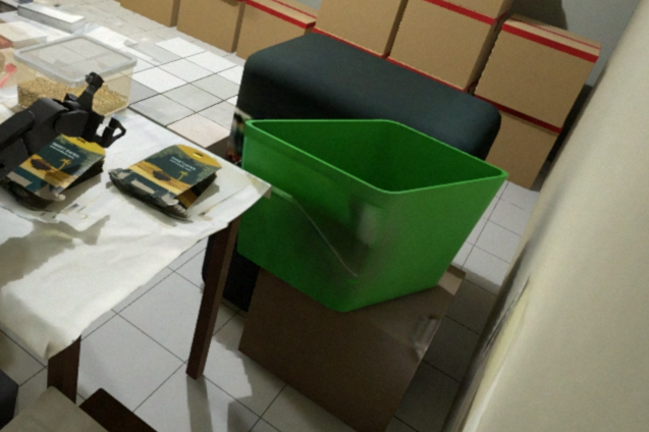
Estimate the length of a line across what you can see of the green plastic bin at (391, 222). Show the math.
True span ≈ 55.1 cm
Edges: (367, 305), (377, 120)
Span in pixels = √((377 - 367)² + (305 - 120)²) = 185 px
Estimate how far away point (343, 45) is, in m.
2.476
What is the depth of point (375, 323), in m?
1.652
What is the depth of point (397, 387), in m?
1.678
